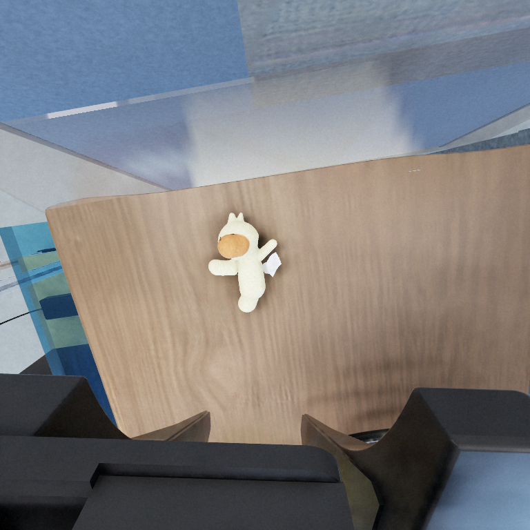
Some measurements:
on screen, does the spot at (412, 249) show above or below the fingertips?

above

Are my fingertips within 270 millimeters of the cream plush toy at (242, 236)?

yes

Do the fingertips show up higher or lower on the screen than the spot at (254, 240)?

lower

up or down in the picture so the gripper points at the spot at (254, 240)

up

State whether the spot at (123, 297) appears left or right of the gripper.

left

